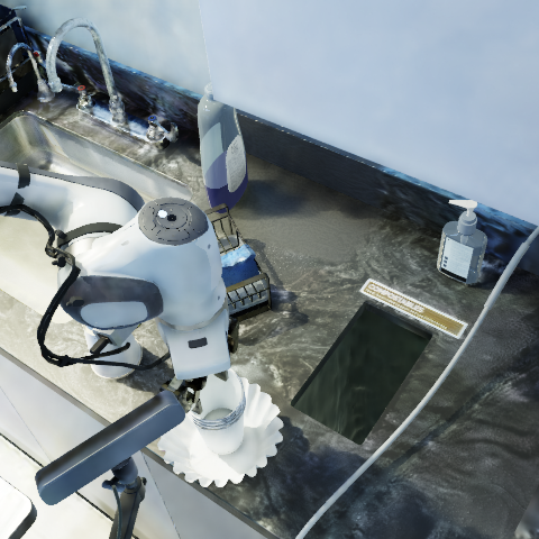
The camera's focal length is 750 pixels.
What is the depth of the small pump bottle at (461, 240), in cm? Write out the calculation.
Real size ≈ 7.1 cm
Opposite edges: (441, 237), (486, 245)
Size in the image = √((486 − 441)² + (245 − 237)²) = 46 px
Distance = focal length × real size ÷ size in the image = 750 × 7.1 ÷ 46 = 115.8 cm
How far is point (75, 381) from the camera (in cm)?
123.1
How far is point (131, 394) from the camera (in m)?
1.20
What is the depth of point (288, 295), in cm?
129.1
